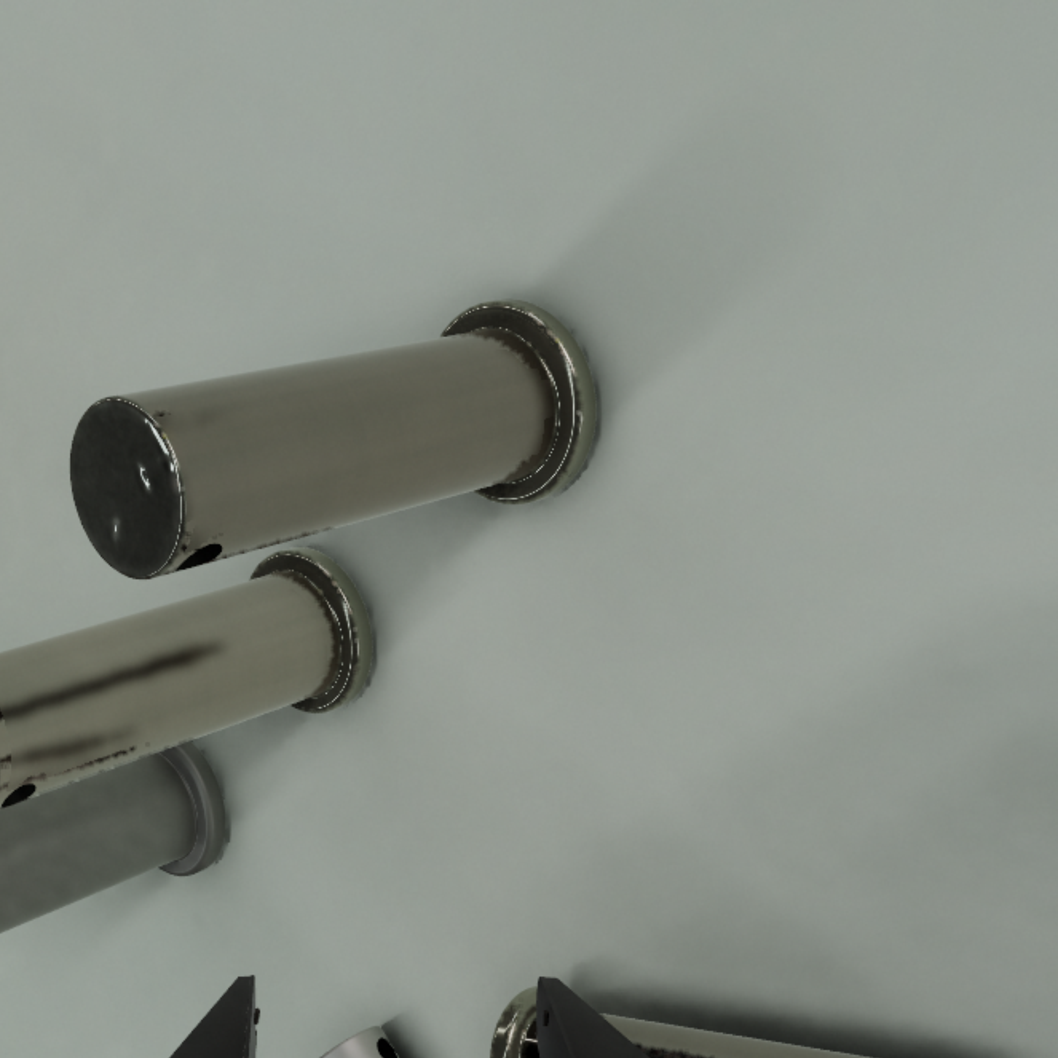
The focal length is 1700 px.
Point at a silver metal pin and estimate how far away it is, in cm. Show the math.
Pixel: (221, 674)
Endpoints: (121, 617), (165, 749)
Apparent size = sqrt((165 - 121)**2 + (749 - 617)**2) = 139 px
Actual size ~ 1.9 cm
Distance from the camera = focal length * actual size / apparent size = 1700 * 1.9 / 139 = 23.2 cm
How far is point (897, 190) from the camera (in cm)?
17.8
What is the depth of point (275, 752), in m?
0.27
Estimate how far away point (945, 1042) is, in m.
0.20
